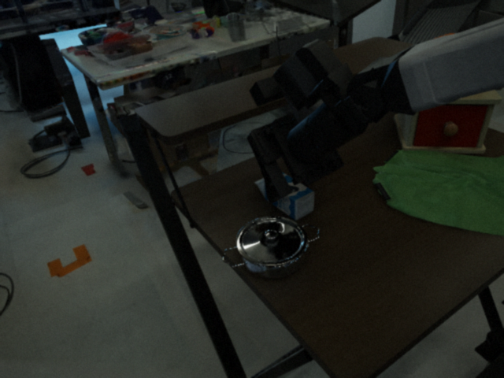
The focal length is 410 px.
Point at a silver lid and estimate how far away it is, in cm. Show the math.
Location: (253, 241)
Opposite edges: (235, 241), (307, 241)
Apparent size = 307 − 235 = 72 px
Actual size ≈ 9.9 cm
Depth = focal length × actual size / apparent size = 410 × 9.9 / 72 = 56.4 cm
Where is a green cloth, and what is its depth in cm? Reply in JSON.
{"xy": [405, 190], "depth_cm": 68.2}
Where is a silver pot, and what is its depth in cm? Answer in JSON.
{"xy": [289, 268], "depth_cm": 53.4}
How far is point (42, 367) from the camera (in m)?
1.24
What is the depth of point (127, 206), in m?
1.86
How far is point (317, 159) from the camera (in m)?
0.54
